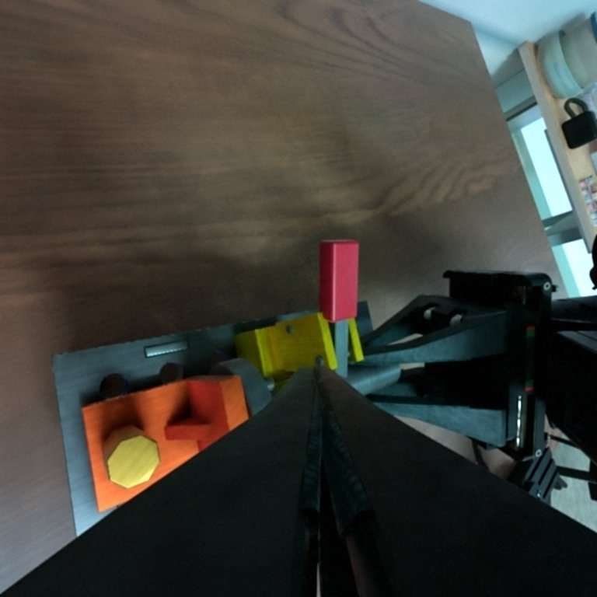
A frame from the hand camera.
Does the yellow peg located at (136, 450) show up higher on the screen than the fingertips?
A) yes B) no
B
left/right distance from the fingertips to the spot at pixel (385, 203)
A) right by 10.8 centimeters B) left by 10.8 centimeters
A
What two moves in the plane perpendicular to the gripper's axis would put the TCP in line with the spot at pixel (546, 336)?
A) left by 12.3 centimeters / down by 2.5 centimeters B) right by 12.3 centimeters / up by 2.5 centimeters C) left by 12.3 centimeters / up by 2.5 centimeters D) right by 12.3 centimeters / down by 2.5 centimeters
D
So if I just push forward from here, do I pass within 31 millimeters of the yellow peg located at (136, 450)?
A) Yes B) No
B
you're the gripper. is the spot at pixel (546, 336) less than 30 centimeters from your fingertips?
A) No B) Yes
B
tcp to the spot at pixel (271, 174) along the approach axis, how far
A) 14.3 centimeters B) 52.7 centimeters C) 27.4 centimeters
C
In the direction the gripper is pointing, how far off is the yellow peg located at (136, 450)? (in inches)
0.5 inches
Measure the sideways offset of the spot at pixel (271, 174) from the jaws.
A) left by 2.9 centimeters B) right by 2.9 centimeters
A
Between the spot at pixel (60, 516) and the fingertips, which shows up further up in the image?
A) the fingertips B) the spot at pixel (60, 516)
A
